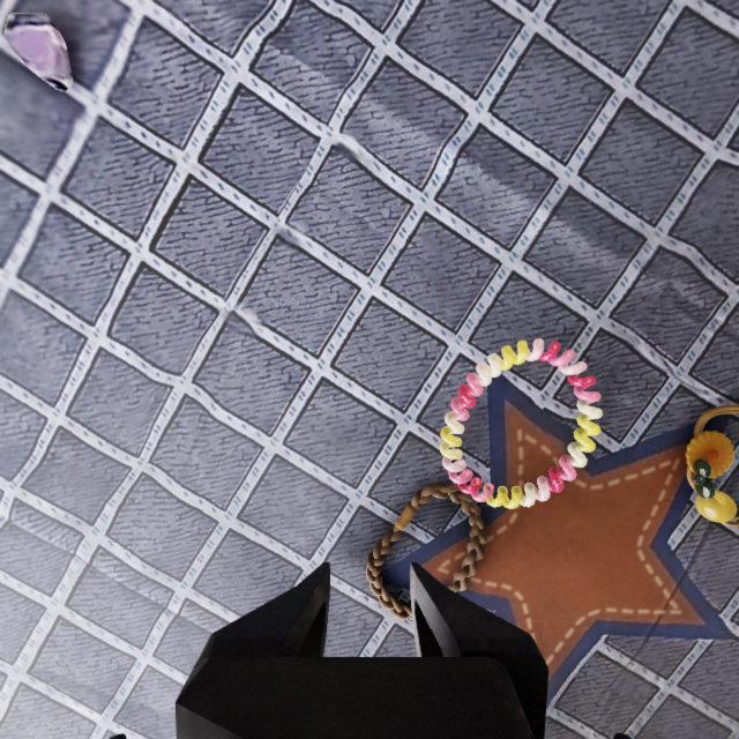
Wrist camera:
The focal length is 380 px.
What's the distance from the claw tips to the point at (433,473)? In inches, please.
2.0in away.
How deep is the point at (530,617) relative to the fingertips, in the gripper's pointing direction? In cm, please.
0.9cm forward.
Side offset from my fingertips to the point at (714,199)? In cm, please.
Close to 13.7cm to the right.
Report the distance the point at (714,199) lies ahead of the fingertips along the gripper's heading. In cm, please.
The point at (714,199) is 0.8cm ahead.
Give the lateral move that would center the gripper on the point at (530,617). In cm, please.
From here, 7.4cm to the right.
